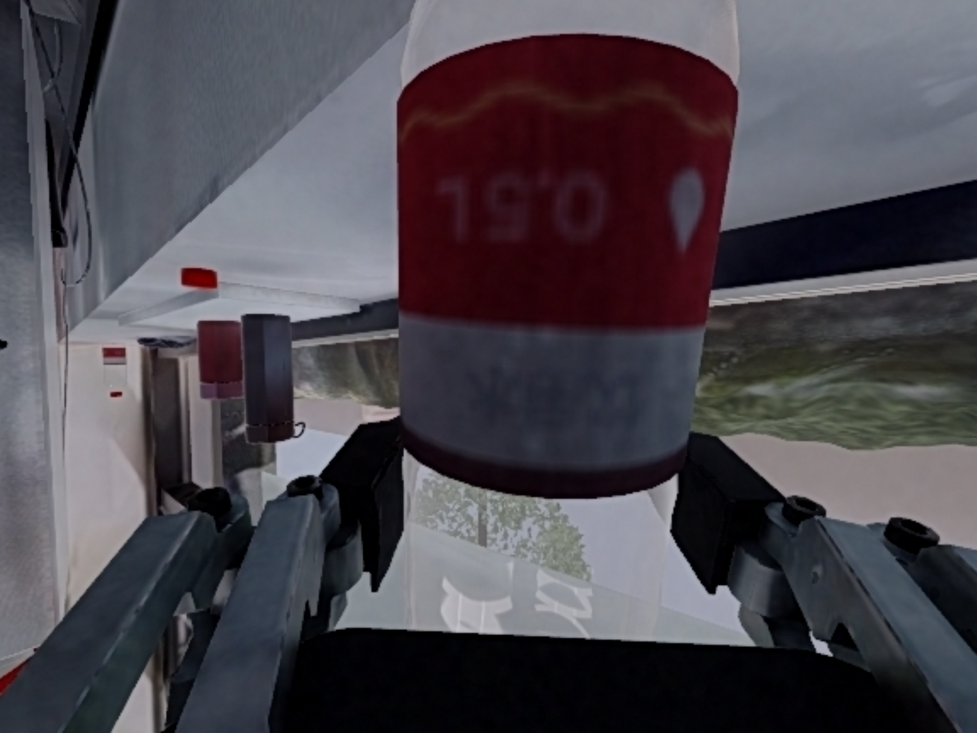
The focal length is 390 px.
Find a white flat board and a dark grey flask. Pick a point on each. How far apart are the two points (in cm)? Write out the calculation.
White flat board: pixel (306, 304), depth ≈ 54.5 cm
Dark grey flask: pixel (275, 382), depth ≈ 61.3 cm
Difference across the image ≈ 13.7 cm
Depth difference = 61.3 − 54.5 = 6.8 cm
Straight-line distance = √(difference across the image² + depth difference²) = √(13.7² + 6.8²) = 15.3 cm
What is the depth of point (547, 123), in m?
0.051
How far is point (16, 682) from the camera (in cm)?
3.0
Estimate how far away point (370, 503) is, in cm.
7.1
